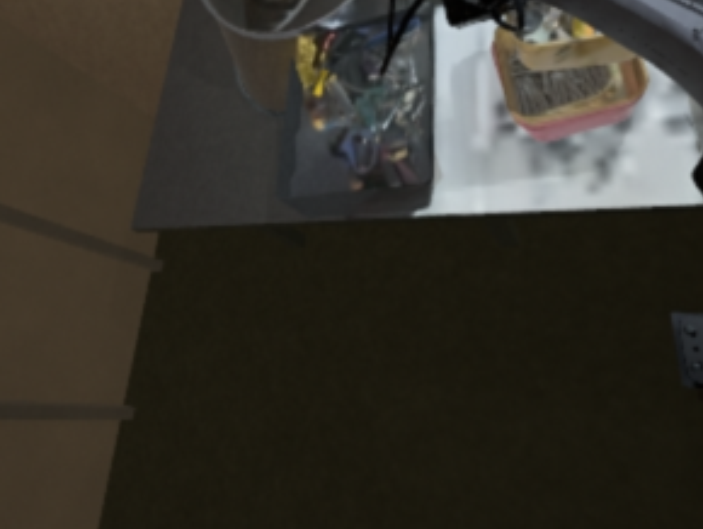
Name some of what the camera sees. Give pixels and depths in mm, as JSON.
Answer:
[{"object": "black toolbox", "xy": [309, 180], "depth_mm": 856}]

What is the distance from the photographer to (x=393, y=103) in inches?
32.22

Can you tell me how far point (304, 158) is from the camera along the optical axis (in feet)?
2.87

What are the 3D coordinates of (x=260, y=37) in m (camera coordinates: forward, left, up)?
(0.858, 0.171, 0.454)

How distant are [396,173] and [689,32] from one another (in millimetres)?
499

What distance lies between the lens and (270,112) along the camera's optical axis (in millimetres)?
982

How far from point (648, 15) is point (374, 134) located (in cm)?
53.7

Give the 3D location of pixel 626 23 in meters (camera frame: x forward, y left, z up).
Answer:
(0.318, -0.160, 0.153)

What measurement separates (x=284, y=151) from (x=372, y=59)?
0.24m

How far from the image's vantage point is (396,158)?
0.78 m

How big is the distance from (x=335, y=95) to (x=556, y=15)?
0.38 meters

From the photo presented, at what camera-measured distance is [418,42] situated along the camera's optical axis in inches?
32.13

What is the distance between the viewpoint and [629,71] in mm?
714

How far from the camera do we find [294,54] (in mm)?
869

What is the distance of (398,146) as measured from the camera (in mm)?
793
